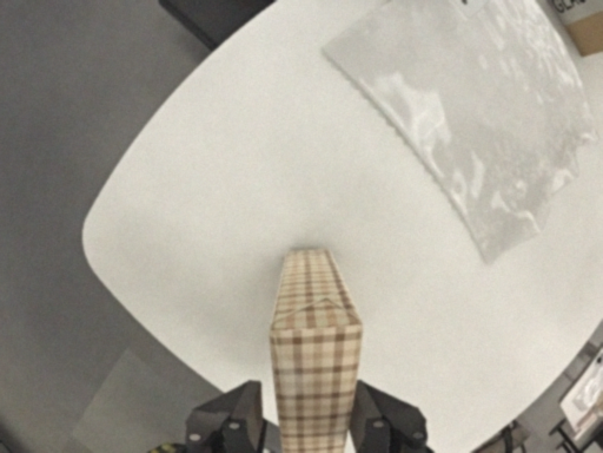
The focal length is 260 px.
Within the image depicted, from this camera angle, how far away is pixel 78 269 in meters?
1.047

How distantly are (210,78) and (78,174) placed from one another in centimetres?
131.0

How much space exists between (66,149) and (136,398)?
5.089 feet

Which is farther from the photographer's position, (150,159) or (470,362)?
(470,362)

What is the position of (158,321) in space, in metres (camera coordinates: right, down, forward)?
(-0.124, 0.082, 0.194)

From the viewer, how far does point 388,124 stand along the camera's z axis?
6.40 inches

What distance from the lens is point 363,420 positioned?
79 mm

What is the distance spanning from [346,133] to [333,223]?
2.39 inches

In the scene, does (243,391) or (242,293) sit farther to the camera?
(242,293)

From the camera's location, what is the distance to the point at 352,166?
0.554 ft

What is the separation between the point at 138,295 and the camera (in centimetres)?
18.9

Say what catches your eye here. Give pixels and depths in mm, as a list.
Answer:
- bigger plaid box [319,353]: 79 mm
- clear bubble wrap [515,123]: 156 mm

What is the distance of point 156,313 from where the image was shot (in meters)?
0.192

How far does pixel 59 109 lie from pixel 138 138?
147.5cm

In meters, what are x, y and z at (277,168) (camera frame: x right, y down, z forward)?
(-0.016, -0.038, 0.169)

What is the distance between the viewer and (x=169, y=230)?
17.8 cm

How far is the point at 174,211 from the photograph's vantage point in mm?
175

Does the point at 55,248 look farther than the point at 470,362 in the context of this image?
Yes
